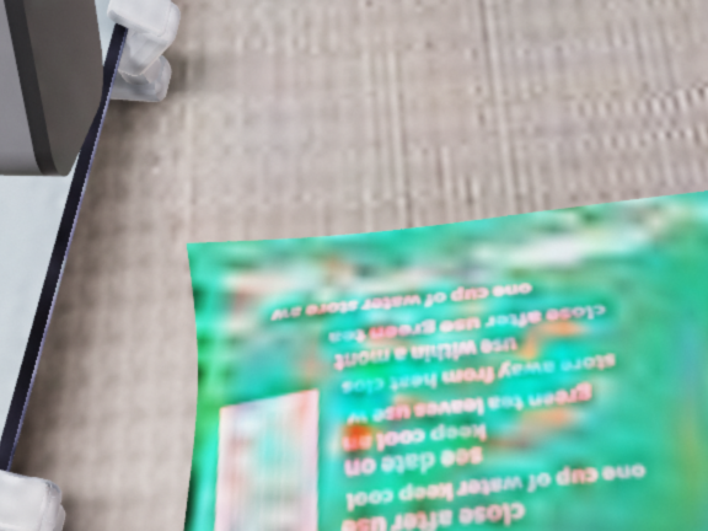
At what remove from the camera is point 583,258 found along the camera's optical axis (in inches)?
6.47

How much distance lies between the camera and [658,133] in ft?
1.040

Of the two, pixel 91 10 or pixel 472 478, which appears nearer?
pixel 91 10

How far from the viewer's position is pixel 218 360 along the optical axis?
0.163m

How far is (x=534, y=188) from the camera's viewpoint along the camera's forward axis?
31.4 centimetres

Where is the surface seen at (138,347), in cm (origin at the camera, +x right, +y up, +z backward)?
(-6.1, -2.3, -30.8)

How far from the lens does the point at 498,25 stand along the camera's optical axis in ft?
1.110

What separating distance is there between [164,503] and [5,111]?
0.682 ft

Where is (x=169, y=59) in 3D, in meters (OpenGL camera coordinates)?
(-0.059, 0.066, -0.346)

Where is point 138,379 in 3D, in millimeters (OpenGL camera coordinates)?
(-60, -32, -304)

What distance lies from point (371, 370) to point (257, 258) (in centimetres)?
2.8

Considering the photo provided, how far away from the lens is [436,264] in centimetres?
16.7

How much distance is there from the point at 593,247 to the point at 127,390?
17.4 cm

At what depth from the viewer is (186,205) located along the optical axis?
0.324 metres

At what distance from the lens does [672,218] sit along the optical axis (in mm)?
167

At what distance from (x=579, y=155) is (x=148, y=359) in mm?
138

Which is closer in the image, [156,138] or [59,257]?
[59,257]

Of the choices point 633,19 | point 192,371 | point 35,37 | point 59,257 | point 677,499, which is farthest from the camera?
point 633,19

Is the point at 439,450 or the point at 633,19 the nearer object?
the point at 439,450

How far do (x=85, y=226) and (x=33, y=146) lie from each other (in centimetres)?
23.2

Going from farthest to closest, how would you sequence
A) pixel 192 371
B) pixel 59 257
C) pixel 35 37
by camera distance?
pixel 192 371, pixel 59 257, pixel 35 37

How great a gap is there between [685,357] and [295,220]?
178 millimetres

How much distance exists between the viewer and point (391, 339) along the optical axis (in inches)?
6.23
